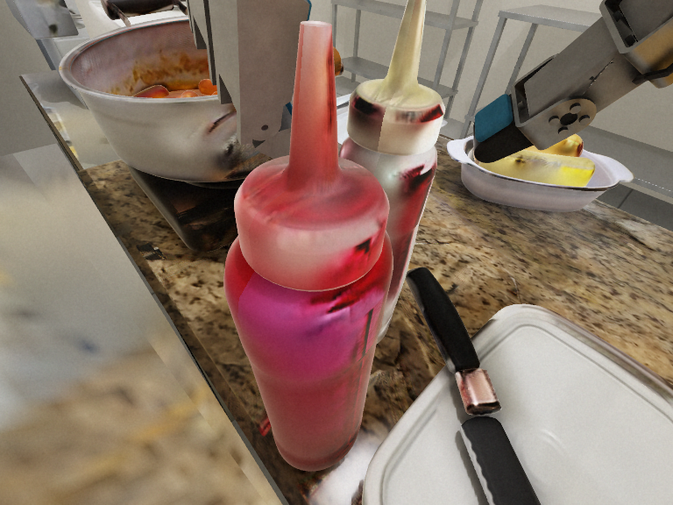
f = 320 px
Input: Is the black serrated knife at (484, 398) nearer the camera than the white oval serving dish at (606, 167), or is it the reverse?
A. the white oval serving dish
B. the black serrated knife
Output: B.
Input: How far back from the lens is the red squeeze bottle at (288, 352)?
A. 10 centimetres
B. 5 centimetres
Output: A.
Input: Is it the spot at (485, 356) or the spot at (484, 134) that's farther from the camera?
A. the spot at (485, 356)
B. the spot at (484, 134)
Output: A.
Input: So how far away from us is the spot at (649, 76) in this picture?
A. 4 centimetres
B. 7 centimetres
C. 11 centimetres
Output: C.
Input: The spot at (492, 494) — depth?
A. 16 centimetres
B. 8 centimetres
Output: A.
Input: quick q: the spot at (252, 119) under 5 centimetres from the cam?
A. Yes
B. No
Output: B.
